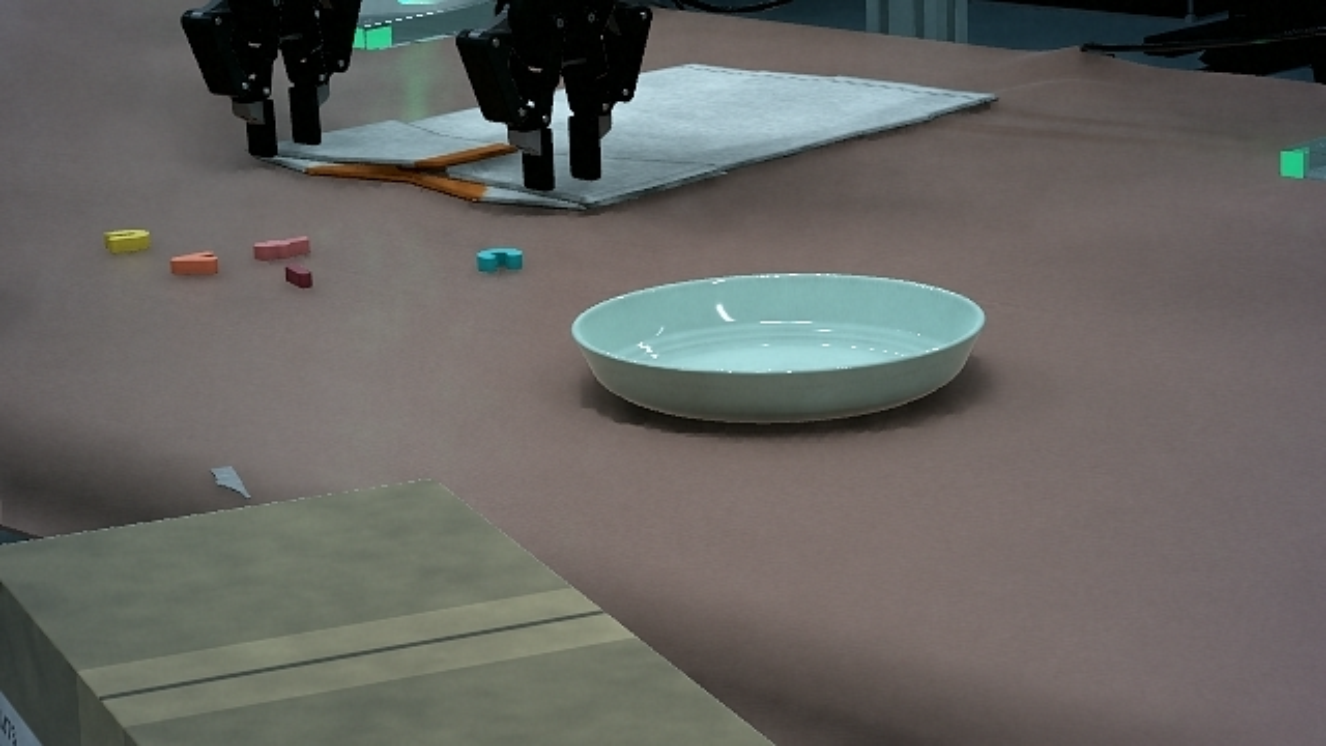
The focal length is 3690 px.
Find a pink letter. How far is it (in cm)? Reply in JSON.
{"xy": [274, 251], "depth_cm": 209.6}
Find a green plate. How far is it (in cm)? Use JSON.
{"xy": [740, 351], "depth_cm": 184.0}
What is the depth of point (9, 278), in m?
2.076
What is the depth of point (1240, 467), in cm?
161.7
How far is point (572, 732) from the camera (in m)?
1.036
